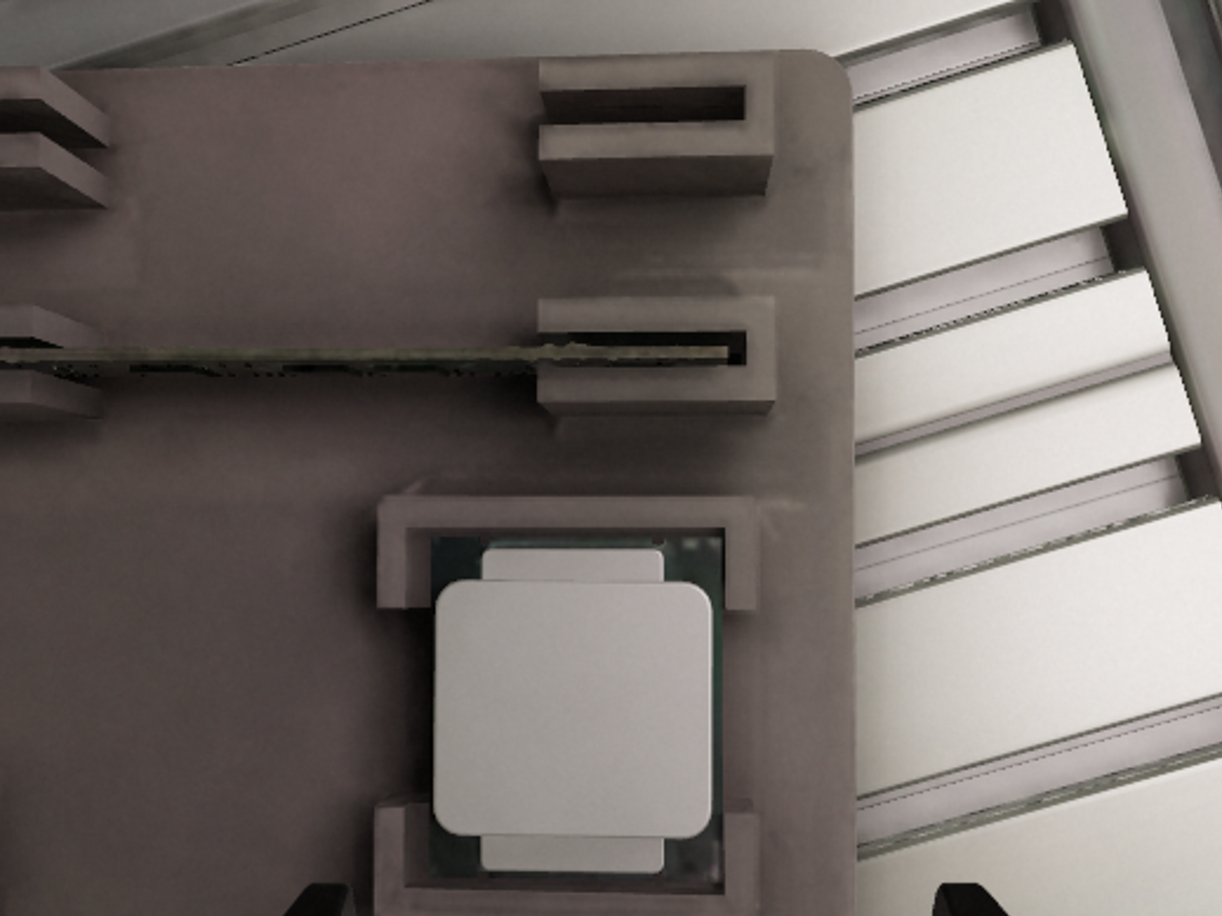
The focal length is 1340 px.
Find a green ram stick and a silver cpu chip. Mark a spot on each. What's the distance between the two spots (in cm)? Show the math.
Green ram stick: pixel (38, 356), depth ≈ 19.5 cm
Silver cpu chip: pixel (580, 728), depth ≈ 20.2 cm
Offset across the image ≈ 9.6 cm
Depth offset = 20.2 − 19.5 = 0.7 cm
Total distance = √(offset across the image² + depth offset²) = √(9.6² + 0.7²) = 9.6 cm
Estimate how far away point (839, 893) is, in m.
0.213
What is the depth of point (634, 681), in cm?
20.2
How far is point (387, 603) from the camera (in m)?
0.207
